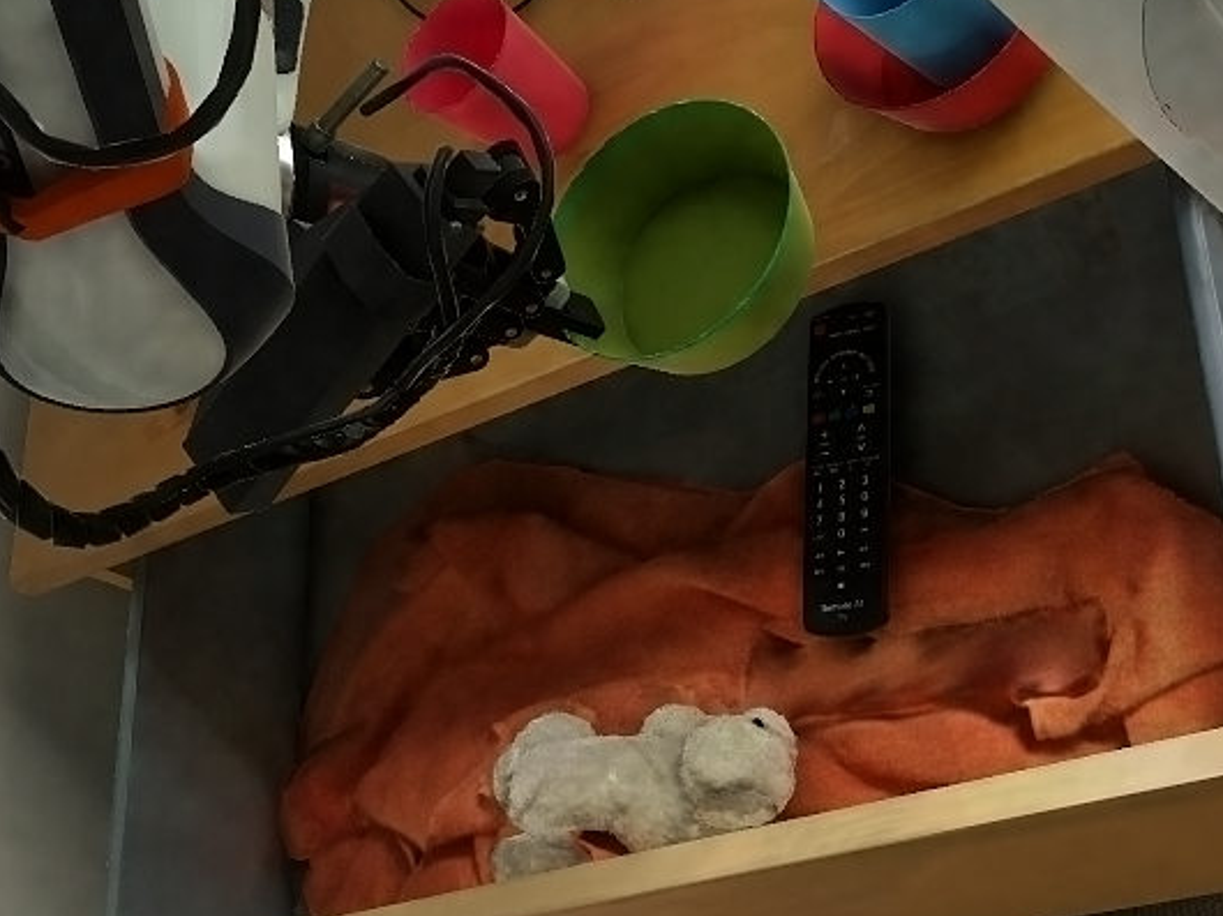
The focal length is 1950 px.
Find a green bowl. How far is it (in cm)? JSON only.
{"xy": [679, 208], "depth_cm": 86.9}
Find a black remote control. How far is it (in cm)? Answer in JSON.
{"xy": [838, 418], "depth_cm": 115.5}
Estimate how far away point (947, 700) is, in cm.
104.4
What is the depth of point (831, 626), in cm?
109.7
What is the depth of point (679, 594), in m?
1.169
